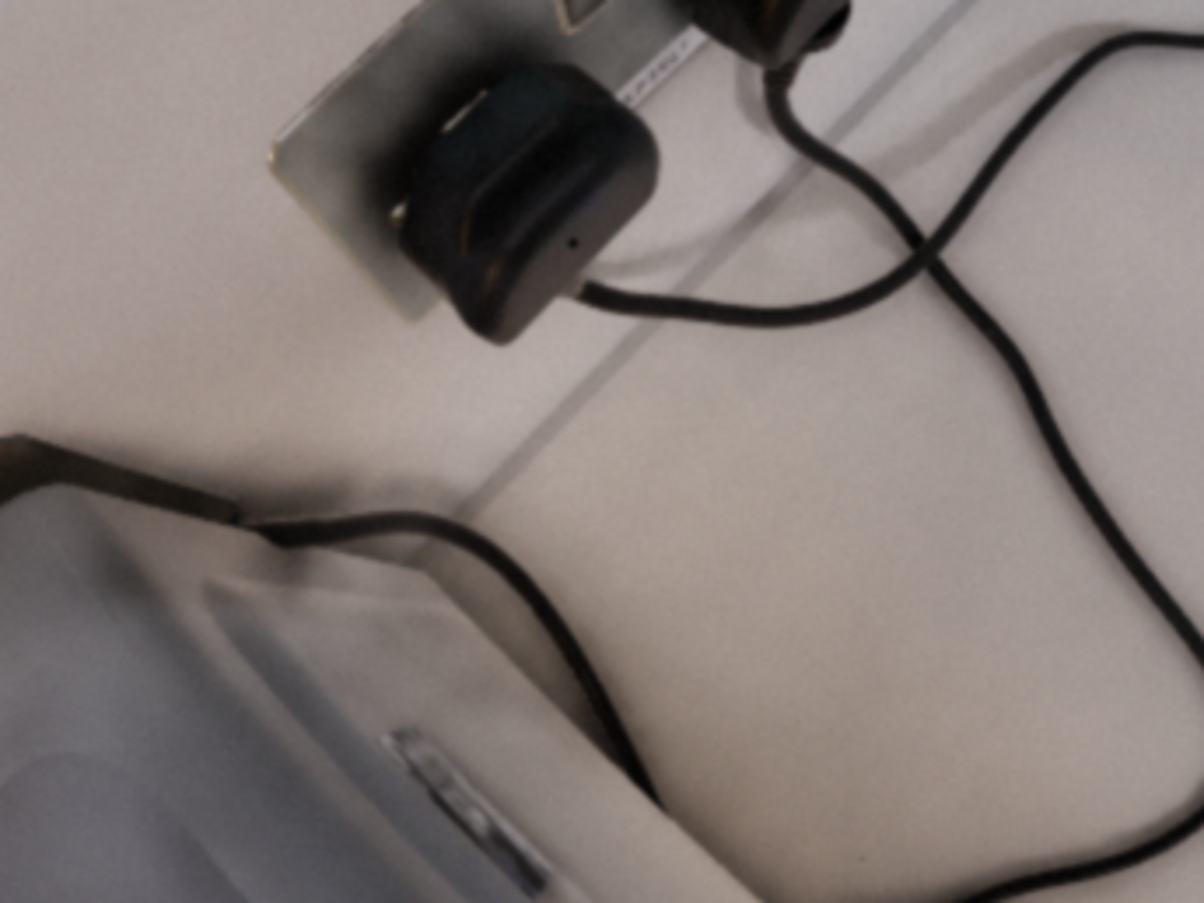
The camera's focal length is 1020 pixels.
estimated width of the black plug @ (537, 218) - 1.9 in
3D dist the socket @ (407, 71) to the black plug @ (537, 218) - 1.4 in
